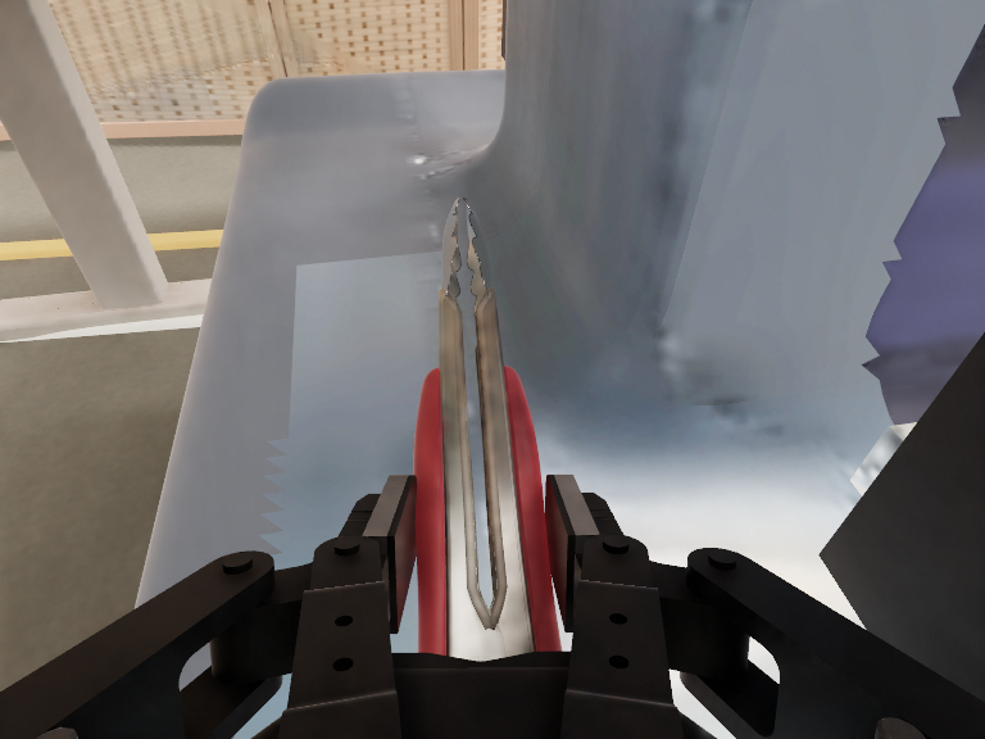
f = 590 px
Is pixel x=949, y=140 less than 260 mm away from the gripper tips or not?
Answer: Yes
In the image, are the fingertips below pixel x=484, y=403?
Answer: Yes
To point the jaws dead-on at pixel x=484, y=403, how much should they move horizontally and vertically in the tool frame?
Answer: Right 1 mm and up 24 mm
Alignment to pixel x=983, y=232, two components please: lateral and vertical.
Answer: Right 171 mm and up 74 mm
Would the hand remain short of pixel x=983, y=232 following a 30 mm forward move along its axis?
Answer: Yes
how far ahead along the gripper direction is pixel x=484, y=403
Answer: Roughly 24 mm
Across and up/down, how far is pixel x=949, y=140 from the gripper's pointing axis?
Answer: Right 137 mm and up 99 mm
